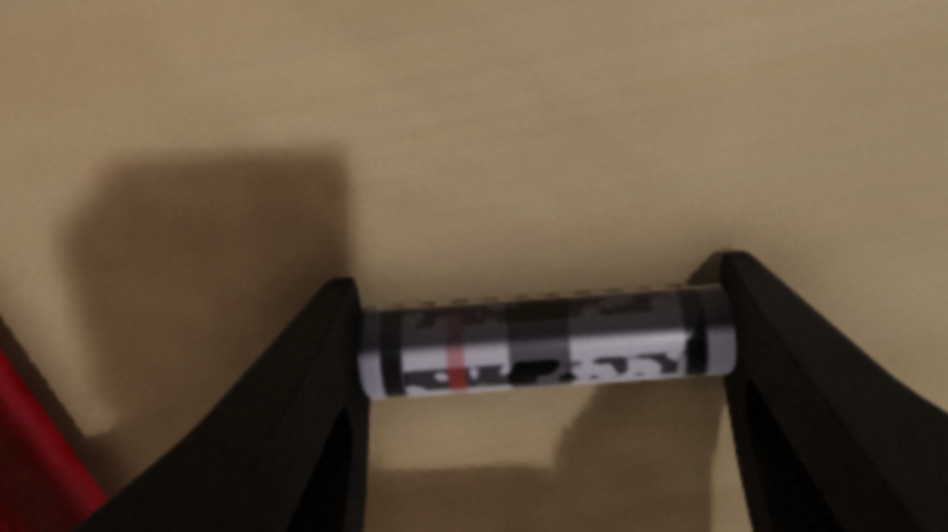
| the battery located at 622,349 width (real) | 1.0 cm |
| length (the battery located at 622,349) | 4.2 cm |
